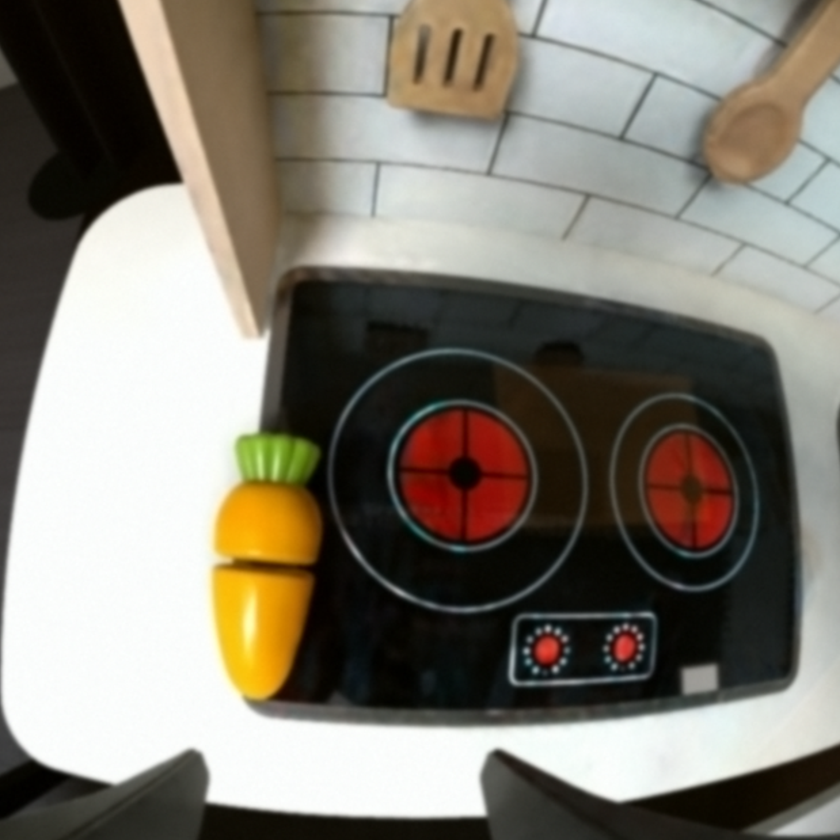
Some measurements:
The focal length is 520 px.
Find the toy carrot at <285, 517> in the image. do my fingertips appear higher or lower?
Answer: lower
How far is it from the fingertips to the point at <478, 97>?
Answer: 0.195 m
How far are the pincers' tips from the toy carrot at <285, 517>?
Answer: 0.082 m
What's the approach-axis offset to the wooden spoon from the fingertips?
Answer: 0.097 m
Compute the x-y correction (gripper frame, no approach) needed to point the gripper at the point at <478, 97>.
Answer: right by 0.043 m, then up by 0.153 m
